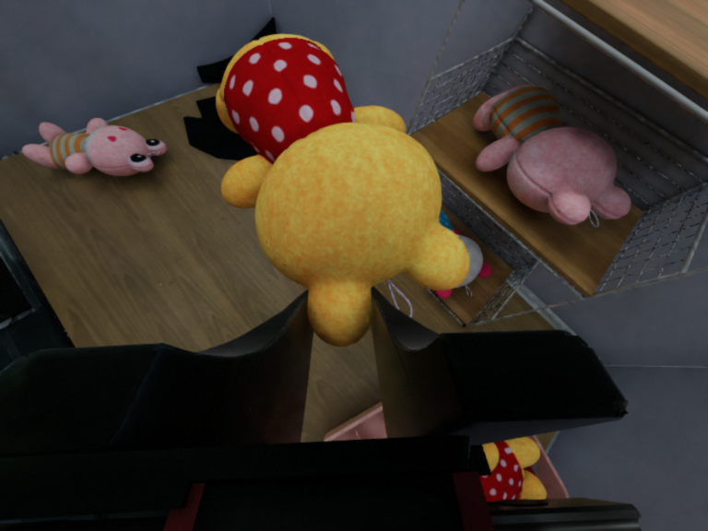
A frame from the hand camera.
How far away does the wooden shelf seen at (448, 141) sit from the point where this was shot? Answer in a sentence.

Its depth is about 13 in.

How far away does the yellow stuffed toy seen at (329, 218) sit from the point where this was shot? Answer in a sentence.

Its depth is about 4 in.

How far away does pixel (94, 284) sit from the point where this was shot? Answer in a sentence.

Its depth is about 17 in.

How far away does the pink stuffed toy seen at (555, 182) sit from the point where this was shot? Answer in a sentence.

Its depth is about 10 in.

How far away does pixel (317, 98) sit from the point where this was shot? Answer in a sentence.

Its depth is about 5 in.

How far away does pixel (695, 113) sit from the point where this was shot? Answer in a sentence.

Its depth is about 6 in.

